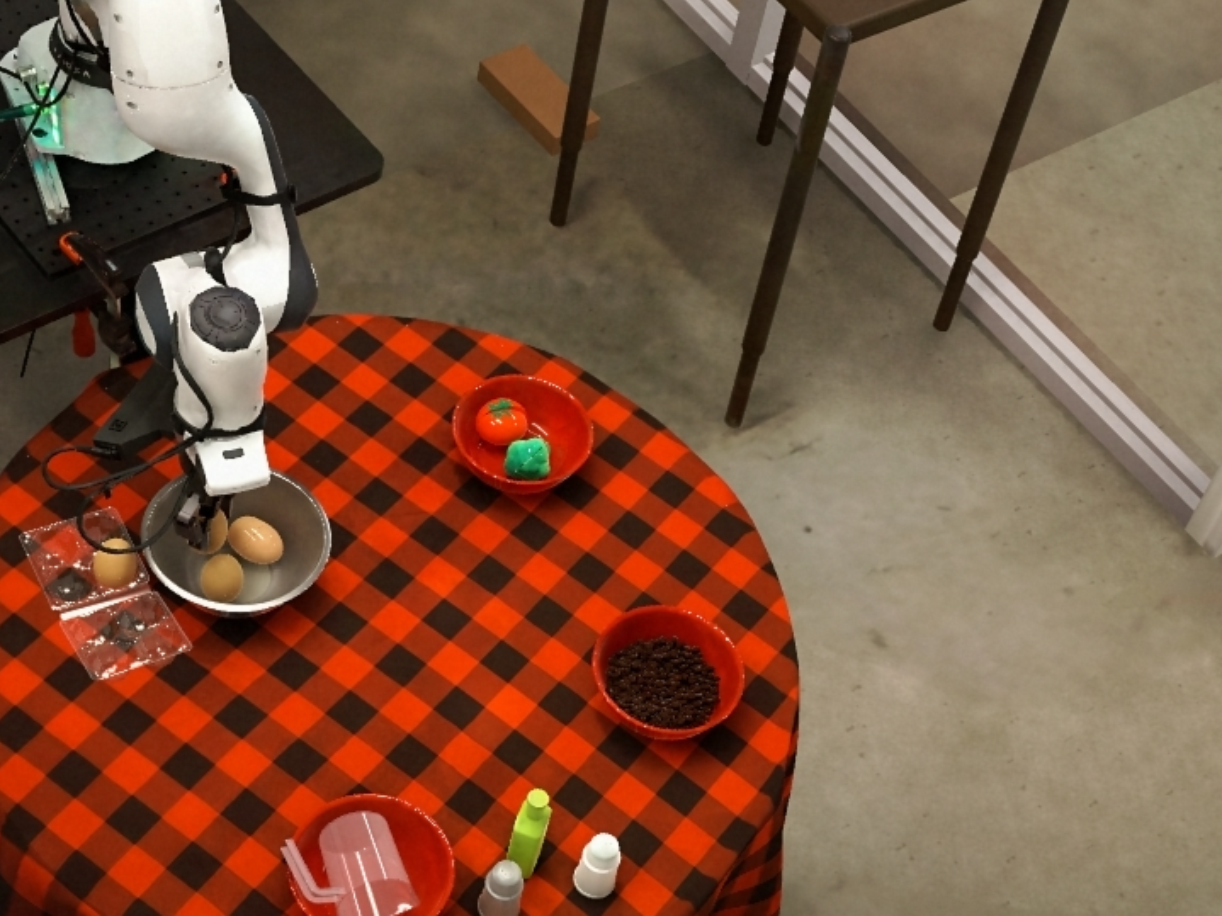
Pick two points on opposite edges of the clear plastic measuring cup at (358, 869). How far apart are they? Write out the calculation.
Physical span: about 10.1 cm
Endpoints: (303, 893), (398, 853)
Span in pixels = sqrt((398 - 303)^2 + (893 - 853)^2) = 103 px
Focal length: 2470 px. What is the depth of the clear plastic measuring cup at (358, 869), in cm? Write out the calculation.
Depth = focal length * physical span / span in pixels = 2470 * 10.1 / 103 = 242.2 cm
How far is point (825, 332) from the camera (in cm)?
409.5
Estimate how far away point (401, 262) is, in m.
4.031
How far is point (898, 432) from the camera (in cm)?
397.9
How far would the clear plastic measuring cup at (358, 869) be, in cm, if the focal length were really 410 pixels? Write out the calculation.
Depth = focal length * physical span / span in pixels = 410 * 10.1 / 103 = 40.2 cm
